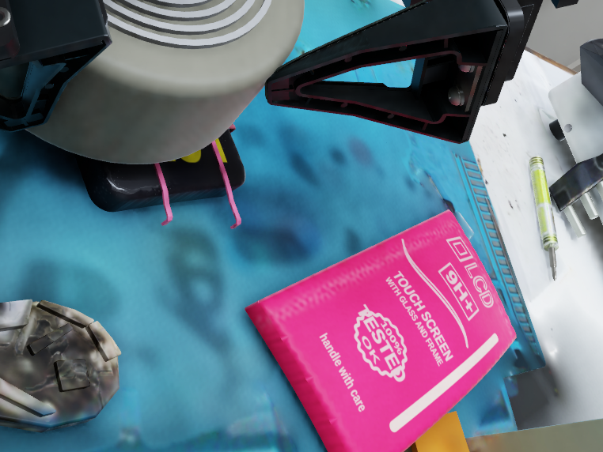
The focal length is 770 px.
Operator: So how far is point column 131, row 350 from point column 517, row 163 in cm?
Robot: 39.2cm
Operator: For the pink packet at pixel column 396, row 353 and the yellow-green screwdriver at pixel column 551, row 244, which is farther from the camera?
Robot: the yellow-green screwdriver
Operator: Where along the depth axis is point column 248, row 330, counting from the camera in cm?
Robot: 32.2cm
